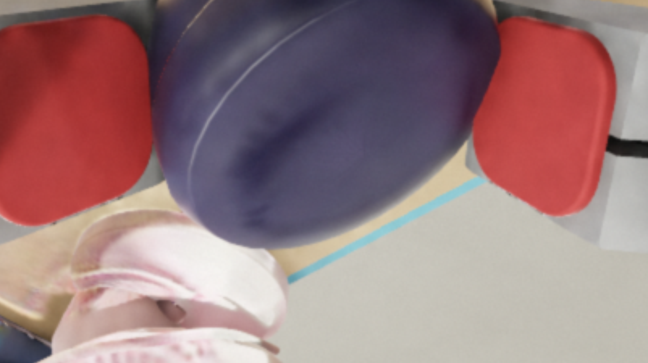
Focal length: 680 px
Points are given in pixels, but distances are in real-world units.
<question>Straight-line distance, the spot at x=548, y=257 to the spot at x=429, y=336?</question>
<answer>About 41.7 centimeters apart.</answer>
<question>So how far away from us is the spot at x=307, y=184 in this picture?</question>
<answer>Approximately 11.9 centimeters.</answer>
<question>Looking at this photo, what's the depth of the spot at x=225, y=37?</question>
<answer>Somewhere near 9.7 centimeters.</answer>
